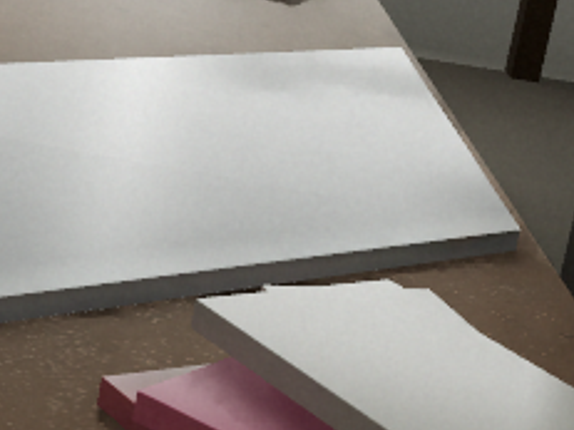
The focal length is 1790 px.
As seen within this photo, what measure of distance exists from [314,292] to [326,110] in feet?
1.889

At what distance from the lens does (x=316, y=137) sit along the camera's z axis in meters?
1.405

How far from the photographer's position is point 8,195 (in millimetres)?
1139

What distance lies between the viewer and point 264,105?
1.472 meters

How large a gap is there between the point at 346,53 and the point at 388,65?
4.6cm

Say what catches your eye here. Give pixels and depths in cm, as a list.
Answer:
- white panel (488, 406): 83.1 cm

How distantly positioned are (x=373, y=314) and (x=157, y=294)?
18.4 cm

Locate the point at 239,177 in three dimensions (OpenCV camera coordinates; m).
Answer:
(-0.033, -0.026, 1.263)

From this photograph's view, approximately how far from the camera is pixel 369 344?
0.878 m

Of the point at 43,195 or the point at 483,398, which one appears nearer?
the point at 483,398

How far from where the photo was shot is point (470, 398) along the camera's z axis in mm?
836

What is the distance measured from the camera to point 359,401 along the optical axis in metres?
0.809

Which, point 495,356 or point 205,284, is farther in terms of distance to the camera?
point 205,284

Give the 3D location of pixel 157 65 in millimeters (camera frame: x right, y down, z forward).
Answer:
(-111, -128, 1537)

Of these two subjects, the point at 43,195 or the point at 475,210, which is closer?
the point at 43,195

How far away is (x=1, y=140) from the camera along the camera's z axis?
48.98 inches

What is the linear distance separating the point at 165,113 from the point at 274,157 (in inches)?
4.47

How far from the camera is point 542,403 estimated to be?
33.31 inches
